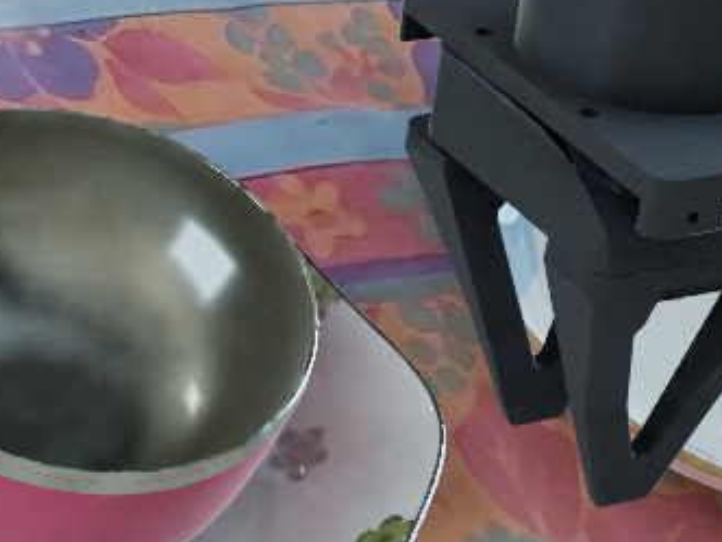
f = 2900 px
distant one of the spot at [705, 373], the spot at [216, 188]: spot at [216, 188]
the spot at [183, 408] observed depth (millimeters): 752
the spot at [716, 466] distance from viewpoint (millimeters): 782
dist the spot at [616, 96] to the spot at [610, 223] (millimeters): 27
the spot at [686, 366]–the spot at [183, 408] distance (millimeters): 163
depth at the spot at [686, 366] (millimeters): 640
distance camera to the spot at [616, 96] (millimeters): 593
